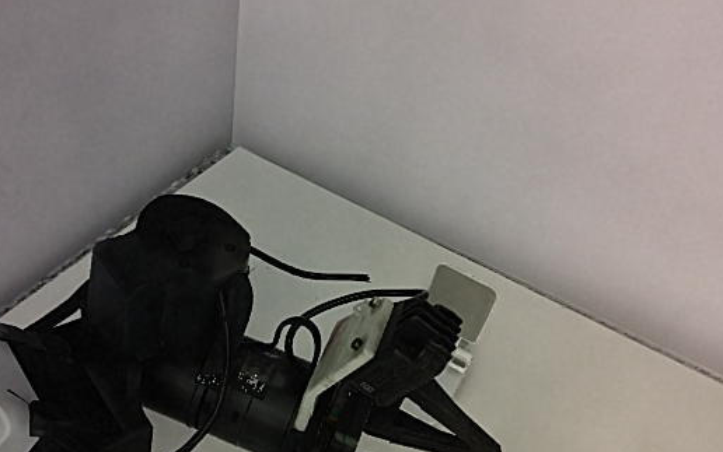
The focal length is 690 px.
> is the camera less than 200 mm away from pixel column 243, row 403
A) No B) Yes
A
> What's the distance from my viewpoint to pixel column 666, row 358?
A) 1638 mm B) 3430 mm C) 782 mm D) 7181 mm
C
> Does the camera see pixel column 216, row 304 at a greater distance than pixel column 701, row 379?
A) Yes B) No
B
